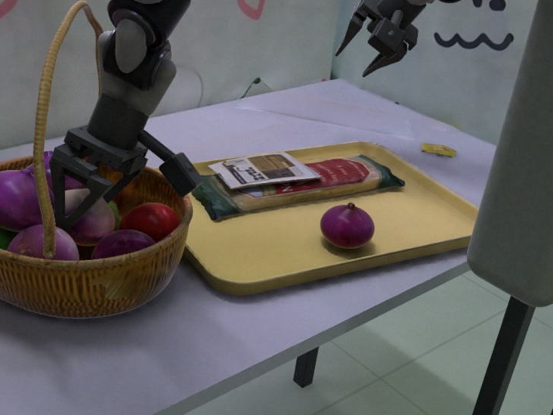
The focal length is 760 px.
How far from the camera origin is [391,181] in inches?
45.05

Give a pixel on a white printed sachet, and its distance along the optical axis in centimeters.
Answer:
[248, 168], 107.7 centimeters

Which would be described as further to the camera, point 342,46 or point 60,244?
point 342,46

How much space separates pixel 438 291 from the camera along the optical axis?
2310 mm

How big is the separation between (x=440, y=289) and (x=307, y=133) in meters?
1.158

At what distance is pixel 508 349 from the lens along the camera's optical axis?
1.361 m

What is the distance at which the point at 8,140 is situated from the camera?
3.696ft

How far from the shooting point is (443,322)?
2169 mm

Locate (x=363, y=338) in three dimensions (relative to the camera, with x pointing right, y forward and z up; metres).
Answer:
(0.233, 2.055, -0.353)

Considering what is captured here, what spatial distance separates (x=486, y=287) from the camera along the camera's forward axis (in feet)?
7.754

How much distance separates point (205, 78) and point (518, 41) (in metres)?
0.532

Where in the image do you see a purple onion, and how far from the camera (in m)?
(336,230), 0.950 m

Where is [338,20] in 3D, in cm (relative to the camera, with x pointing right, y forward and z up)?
(12.3, 153.5, 37.5)

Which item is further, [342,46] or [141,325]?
[342,46]

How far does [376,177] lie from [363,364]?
94.6 centimetres

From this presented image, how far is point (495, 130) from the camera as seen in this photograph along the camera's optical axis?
4.497ft

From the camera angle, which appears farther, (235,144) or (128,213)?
(235,144)

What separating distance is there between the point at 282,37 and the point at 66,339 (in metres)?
0.867

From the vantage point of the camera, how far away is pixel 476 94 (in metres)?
1.369
